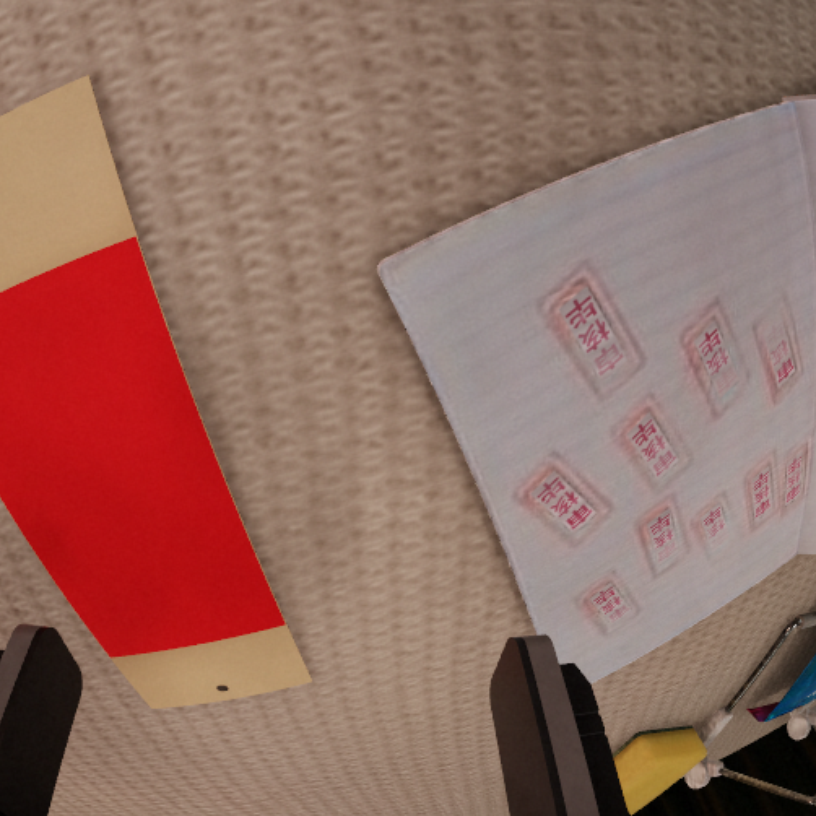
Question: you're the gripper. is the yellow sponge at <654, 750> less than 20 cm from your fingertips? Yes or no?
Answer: no

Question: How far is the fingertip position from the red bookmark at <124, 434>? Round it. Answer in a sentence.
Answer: Distance from the claw tips to the red bookmark at <124, 434> is estimated at 7 cm.

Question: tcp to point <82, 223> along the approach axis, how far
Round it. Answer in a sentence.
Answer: Counting only the direction the gripper points, point <82, 223> is ahead of the jaw tips by 6 cm.

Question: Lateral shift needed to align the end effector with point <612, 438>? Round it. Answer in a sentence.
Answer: The off-center distance of point <612, 438> from the gripper centerline is 9 cm right.

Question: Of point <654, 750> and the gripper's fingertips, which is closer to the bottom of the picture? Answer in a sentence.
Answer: Point <654, 750> is closer to the bottom edge than the gripper's fingertips.

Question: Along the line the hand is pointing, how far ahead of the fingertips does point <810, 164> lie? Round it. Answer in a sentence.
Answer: Counting only the direction the gripper points, point <810, 164> is ahead of the jaw tips by 8 cm.

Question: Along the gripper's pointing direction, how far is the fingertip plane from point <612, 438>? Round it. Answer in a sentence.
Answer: The fingertips would draw even with point <612, 438> after a forward move of 6 cm.

